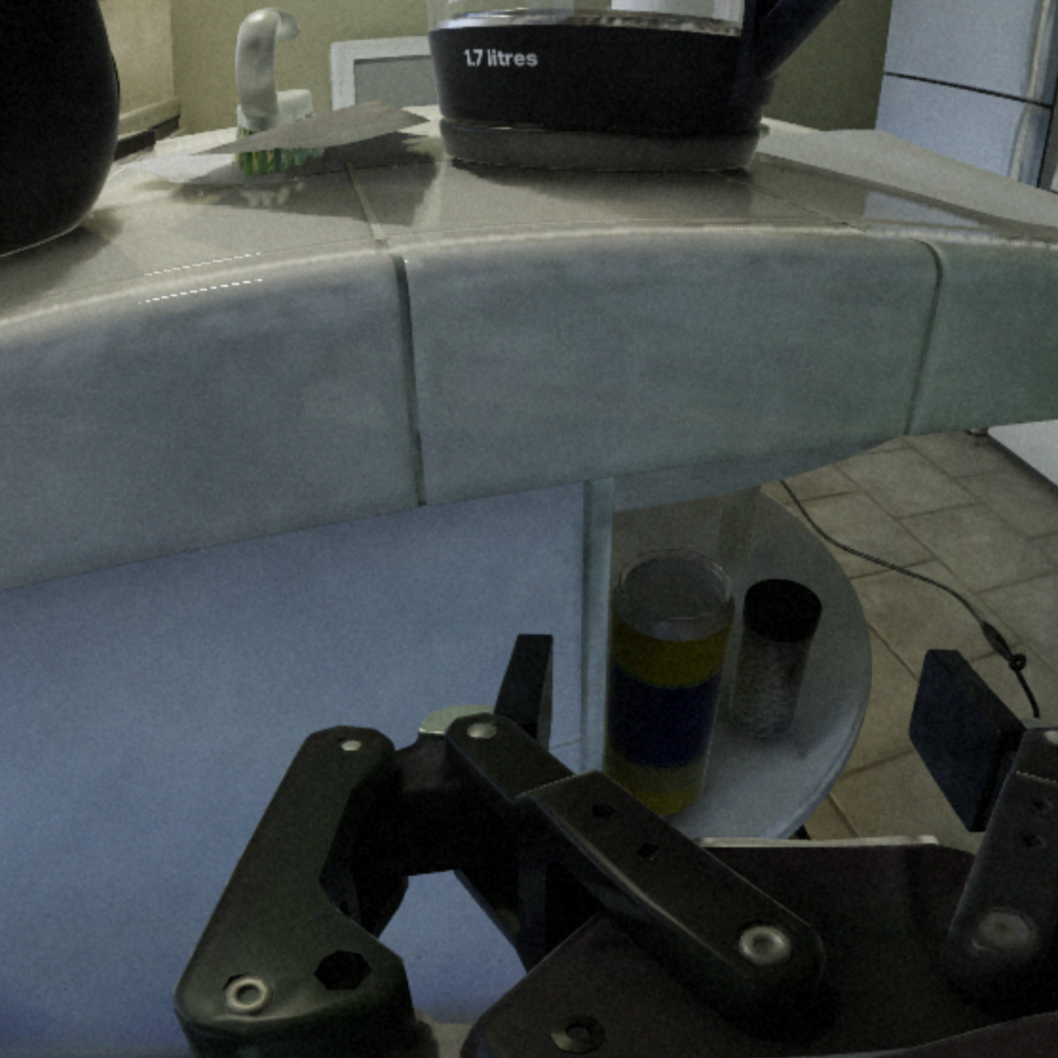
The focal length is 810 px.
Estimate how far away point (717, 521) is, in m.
0.68
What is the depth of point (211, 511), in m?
0.18
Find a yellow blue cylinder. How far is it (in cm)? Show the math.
Position in the image: (656, 679)
Endpoints: (610, 672), (721, 691)
Size in pixels = √((721 - 610)² + (691 - 672)²) = 113 px
True size ≈ 5.5 cm
Depth = focal length · true size / size in pixels = 810 · 5.5 / 113 = 39.4 cm
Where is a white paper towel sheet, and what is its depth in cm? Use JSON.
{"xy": [196, 171], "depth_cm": 32.1}
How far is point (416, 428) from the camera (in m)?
0.19
